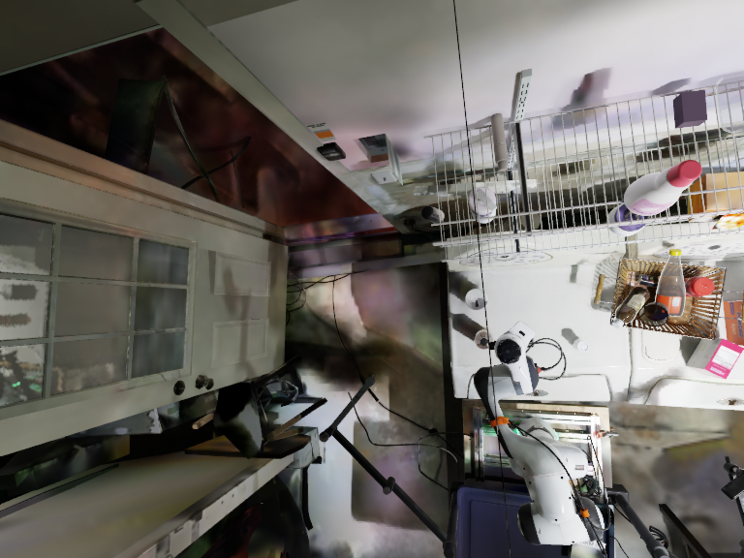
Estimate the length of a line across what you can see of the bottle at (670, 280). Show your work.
Real span ≈ 22.5 cm
Edge pixels: (670, 255), (670, 315)
Span in pixels = 315 - 255 = 60 px
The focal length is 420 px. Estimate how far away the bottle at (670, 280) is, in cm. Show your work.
Distance from the camera = focal length * real span / span in pixels = 420 * 22.5 / 60 = 157.5 cm
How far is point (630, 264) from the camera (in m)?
1.622
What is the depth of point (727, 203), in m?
1.167
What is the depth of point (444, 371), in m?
2.668
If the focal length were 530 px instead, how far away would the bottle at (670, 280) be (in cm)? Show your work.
Distance from the camera = focal length * real span / span in pixels = 530 * 22.5 / 60 = 198.8 cm
